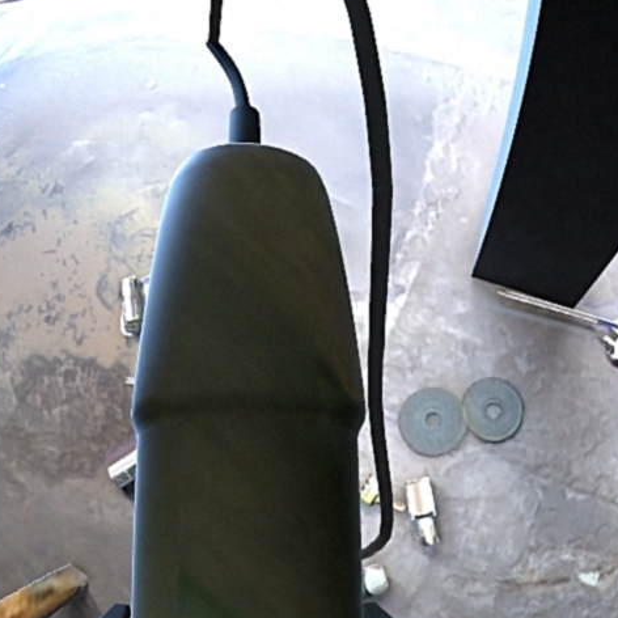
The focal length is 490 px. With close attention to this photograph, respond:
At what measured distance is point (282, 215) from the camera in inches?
5.26

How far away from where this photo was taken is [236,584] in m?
0.09

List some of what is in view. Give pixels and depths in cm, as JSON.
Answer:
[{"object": "shiny metal fitting", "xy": [418, 499], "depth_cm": 47.3}, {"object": "angle grinder", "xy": [274, 305], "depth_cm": 11.8}, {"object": "black power cord", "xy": [377, 270], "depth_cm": 13.8}, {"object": "cutting disc", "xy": [506, 398], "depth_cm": 52.8}]

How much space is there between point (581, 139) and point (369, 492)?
39.0 cm

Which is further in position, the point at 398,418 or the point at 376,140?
the point at 398,418

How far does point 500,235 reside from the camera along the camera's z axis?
496 millimetres

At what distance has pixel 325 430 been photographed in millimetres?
110

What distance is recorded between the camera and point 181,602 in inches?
3.36

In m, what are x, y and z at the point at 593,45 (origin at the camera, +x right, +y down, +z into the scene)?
(0.197, -0.175, 0.260)

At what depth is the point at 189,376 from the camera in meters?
0.11

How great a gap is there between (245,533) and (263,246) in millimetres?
71

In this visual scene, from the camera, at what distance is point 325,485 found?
4.09 inches

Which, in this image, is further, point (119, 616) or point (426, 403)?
point (426, 403)

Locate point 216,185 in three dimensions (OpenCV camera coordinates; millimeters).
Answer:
(-26, -36, 136)

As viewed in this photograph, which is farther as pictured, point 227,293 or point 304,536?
point 227,293

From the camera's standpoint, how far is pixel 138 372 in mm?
118

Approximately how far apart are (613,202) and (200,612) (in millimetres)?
447

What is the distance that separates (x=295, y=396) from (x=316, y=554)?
0.04 metres
